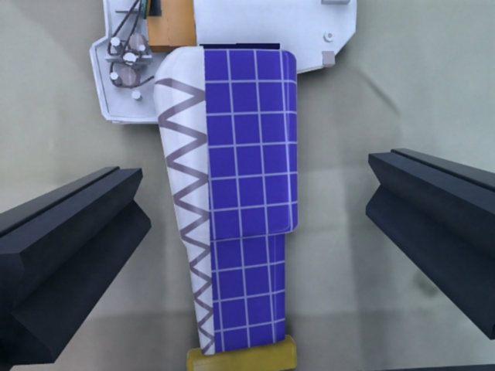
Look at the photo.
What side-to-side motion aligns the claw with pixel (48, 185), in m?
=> left by 0.089 m
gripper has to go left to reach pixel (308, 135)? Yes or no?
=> no
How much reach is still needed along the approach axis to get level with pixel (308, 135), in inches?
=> around 1.0 in
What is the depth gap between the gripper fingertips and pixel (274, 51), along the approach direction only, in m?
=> around 0.010 m
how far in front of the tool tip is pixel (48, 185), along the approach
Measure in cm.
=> around 1.9 cm
